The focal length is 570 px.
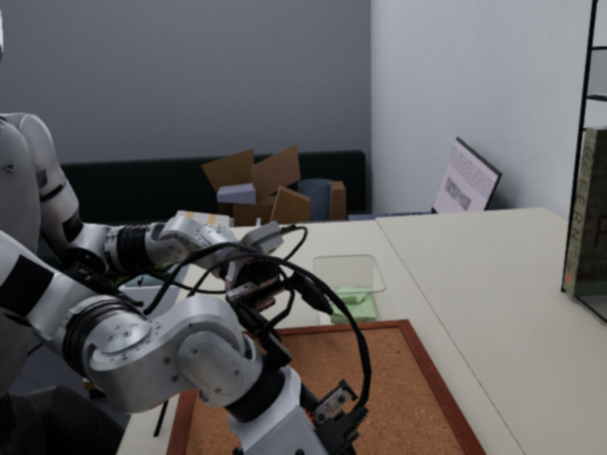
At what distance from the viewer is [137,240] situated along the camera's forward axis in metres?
0.773

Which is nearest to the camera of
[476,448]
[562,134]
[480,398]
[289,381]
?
[289,381]

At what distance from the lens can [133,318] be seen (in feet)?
1.359

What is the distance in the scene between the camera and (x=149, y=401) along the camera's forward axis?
37.8 cm

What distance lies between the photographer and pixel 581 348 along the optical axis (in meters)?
0.728

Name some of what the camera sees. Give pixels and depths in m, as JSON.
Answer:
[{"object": "black framed shelf", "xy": [595, 81], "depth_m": 0.797}]

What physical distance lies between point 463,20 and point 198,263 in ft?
4.755

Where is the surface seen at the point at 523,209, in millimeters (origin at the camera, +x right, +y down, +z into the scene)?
(516, -41, 1337)

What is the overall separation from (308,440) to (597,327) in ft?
1.873

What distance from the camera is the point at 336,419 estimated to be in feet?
1.244

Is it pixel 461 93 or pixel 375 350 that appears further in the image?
pixel 461 93

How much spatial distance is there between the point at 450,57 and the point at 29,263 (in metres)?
1.805

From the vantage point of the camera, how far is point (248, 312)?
680 mm

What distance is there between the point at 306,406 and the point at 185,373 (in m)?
0.097

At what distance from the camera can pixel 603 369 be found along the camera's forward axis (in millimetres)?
680

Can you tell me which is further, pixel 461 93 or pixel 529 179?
pixel 461 93

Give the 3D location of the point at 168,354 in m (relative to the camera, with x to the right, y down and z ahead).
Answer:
(-0.090, 0.085, 0.380)

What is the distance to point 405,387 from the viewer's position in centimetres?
63.8
